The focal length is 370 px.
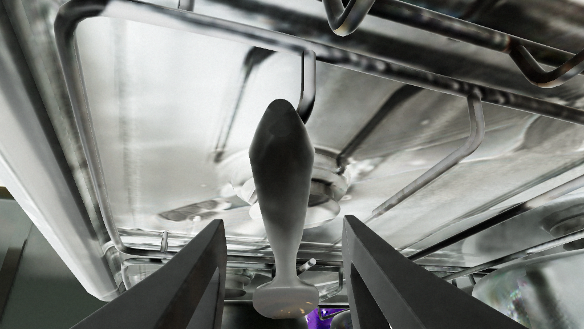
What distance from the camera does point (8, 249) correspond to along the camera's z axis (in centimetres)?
157.3

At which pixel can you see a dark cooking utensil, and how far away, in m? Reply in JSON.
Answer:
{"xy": [271, 165], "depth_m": 0.101}

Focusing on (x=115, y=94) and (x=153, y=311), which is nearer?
(x=153, y=311)

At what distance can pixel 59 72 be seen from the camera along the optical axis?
0.136 meters

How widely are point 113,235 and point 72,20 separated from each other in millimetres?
174

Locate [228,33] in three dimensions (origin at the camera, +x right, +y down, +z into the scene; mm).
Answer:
(-17, -35, 98)

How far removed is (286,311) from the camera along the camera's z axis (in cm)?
32.4

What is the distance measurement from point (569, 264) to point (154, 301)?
24.7 centimetres

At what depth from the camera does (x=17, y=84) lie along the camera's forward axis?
0.413 ft

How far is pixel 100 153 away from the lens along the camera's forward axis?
0.188 meters

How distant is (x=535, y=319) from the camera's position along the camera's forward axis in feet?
0.736

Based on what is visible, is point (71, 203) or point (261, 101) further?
point (71, 203)

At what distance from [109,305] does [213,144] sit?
0.409 feet

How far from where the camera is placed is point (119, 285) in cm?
43.5

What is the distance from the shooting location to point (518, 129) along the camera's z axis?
7.14 inches

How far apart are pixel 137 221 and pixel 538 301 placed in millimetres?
272

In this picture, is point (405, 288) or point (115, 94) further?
point (115, 94)

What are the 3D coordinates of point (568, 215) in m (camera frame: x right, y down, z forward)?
(0.209, 0.039, 0.279)
